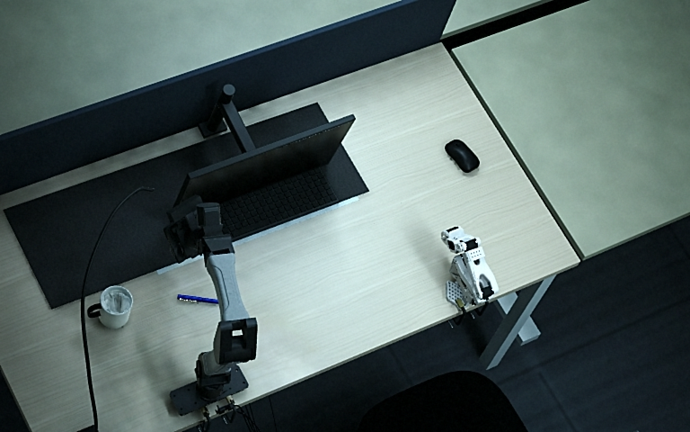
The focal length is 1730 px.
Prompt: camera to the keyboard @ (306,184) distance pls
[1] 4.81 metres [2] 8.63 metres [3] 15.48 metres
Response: 1

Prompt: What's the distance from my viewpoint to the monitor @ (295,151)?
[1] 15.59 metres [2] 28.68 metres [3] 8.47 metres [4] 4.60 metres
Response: 4

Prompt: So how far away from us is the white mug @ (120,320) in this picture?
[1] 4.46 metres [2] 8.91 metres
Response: 1

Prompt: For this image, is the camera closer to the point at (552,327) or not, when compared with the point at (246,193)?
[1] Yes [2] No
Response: 2

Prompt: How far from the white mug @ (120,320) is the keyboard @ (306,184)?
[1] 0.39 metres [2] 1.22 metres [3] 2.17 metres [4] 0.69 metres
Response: 4

